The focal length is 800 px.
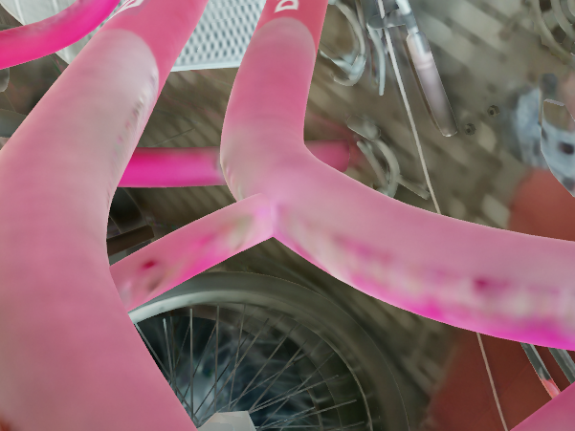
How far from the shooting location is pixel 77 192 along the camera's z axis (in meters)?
0.246

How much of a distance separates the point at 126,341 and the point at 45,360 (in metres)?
0.019

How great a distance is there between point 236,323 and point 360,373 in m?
0.287

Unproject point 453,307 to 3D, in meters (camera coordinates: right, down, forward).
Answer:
(0.044, 0.024, 0.209)

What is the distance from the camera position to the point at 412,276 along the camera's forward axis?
21.4cm

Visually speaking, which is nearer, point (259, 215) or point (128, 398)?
point (128, 398)

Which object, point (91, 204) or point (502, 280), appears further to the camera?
point (91, 204)

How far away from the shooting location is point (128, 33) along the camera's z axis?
1.186 feet

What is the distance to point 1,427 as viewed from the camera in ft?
0.561

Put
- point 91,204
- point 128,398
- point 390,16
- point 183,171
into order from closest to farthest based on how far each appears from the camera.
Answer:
point 128,398 → point 91,204 → point 390,16 → point 183,171

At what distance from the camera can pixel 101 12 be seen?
557 mm

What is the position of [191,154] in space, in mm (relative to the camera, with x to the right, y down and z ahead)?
(-114, -74, 970)

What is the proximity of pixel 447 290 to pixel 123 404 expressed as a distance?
0.088 m

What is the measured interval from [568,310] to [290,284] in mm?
1035

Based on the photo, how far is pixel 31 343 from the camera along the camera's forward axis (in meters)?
0.183

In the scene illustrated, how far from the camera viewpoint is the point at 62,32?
54.9 cm

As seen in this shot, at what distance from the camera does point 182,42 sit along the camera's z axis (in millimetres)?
402
